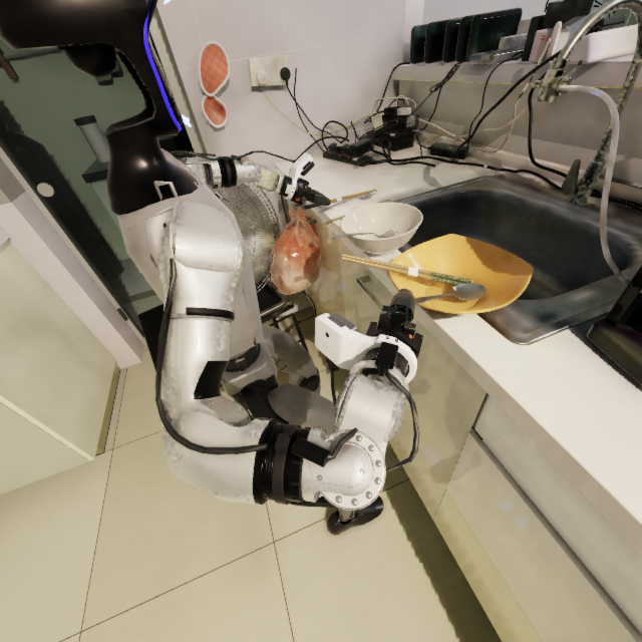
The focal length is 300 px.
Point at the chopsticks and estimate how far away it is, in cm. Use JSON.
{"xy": [400, 270], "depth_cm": 49.4}
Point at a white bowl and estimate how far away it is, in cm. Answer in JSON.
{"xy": [354, 221], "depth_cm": 68.7}
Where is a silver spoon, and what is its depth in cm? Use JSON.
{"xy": [468, 295], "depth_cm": 49.2}
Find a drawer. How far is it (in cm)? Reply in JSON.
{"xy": [534, 565], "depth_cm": 47.2}
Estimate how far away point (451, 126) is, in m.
1.10
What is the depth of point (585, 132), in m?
0.72
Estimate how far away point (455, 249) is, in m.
0.54
